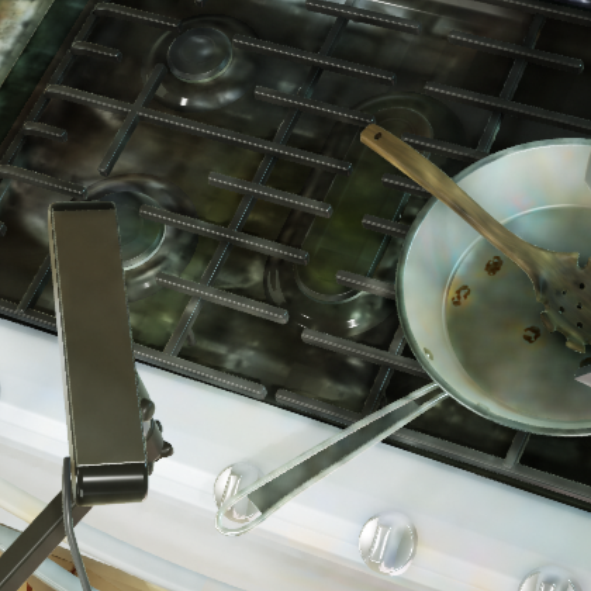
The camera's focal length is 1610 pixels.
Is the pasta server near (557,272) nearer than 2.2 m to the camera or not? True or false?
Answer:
True.
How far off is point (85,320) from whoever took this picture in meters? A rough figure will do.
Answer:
0.8 m.
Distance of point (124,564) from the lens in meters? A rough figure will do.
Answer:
1.3 m.
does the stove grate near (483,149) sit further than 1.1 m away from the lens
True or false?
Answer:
True.
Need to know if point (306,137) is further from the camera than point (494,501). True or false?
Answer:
True.
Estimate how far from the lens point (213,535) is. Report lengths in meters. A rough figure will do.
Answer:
1.4 m.
